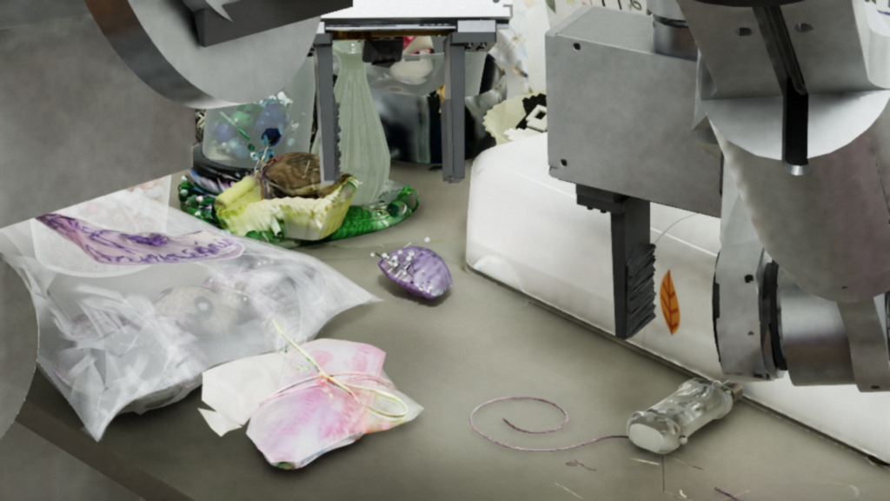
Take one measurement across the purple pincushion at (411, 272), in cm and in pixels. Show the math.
Physical size ≈ 3.7 cm
Opposite edges: (391, 279), (445, 263)
Size in the image = √((445 − 391)² + (279 − 263)²) = 56 px
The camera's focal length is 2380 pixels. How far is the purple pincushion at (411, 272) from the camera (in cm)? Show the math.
Depth = focal length × physical size ÷ size in the image = 2380 × 3.7 ÷ 56 = 157.2 cm
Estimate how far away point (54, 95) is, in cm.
89.2
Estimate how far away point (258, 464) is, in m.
1.302
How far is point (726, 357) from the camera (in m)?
0.980
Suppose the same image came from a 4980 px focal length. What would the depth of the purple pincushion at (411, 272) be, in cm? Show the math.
Depth = focal length × physical size ÷ size in the image = 4980 × 3.7 ÷ 56 = 329.0 cm
